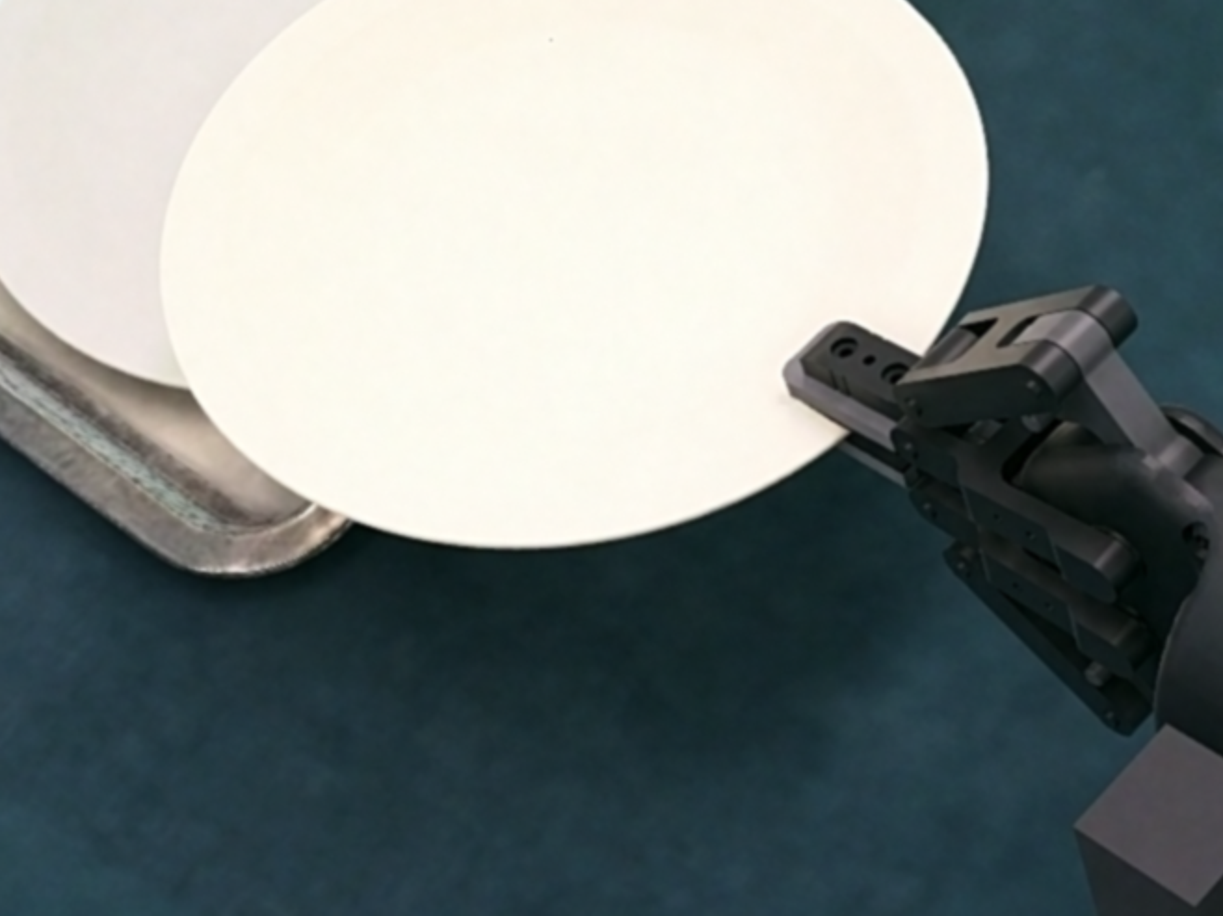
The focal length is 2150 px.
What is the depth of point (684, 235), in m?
0.546
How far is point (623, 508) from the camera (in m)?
0.489
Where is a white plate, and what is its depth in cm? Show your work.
Position in the image: (530, 153)
Edges: (167, 330), (982, 126)
Size in pixels = √((982 − 167)² + (330 − 126)²) = 840 px
True size ≈ 21.0 cm
Distance from the camera = focal length × true size ÷ size in pixels = 2150 × 21.0 ÷ 840 = 53.8 cm
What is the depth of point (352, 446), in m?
0.511
